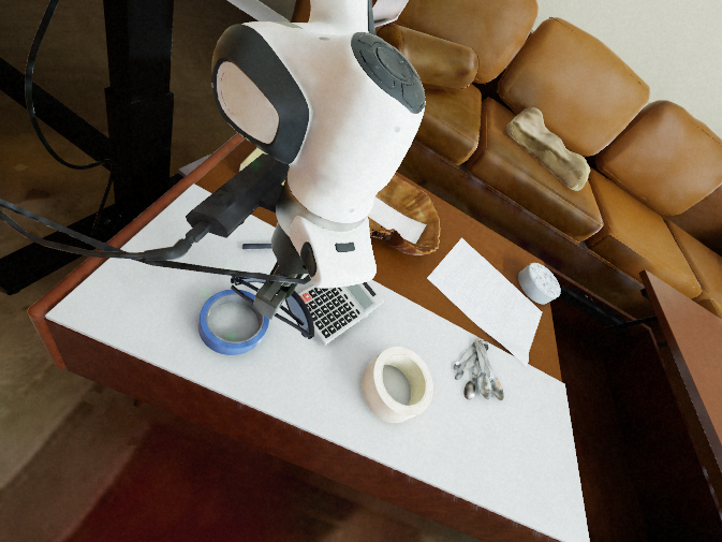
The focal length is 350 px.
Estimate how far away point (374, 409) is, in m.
0.525
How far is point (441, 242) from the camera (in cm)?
88.2
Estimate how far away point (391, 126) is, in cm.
25.4
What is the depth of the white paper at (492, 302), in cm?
82.2
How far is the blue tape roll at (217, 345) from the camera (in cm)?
47.5
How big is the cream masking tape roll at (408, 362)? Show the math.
Physical span ≈ 10.3 cm
Opposite edges: (380, 353), (413, 417)
Span in pixels = √((413 - 380)² + (417 - 353)²) = 72 px
